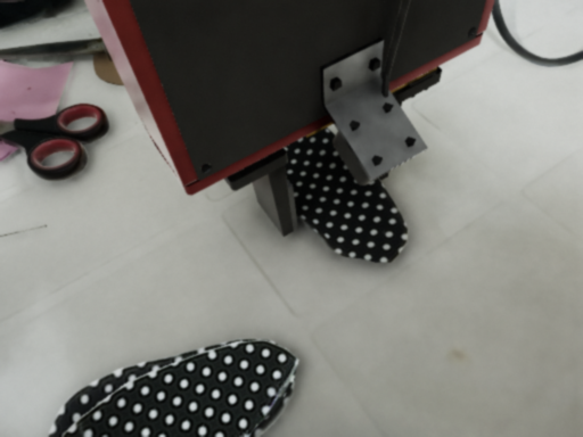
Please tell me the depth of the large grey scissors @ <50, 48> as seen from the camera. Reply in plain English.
Close to 36.0 centimetres.

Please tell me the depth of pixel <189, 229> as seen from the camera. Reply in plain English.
Close to 26.8 centimetres.

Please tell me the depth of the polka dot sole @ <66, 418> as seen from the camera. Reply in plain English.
Close to 21.2 centimetres.

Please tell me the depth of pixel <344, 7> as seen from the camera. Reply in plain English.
Close to 15.6 centimetres.

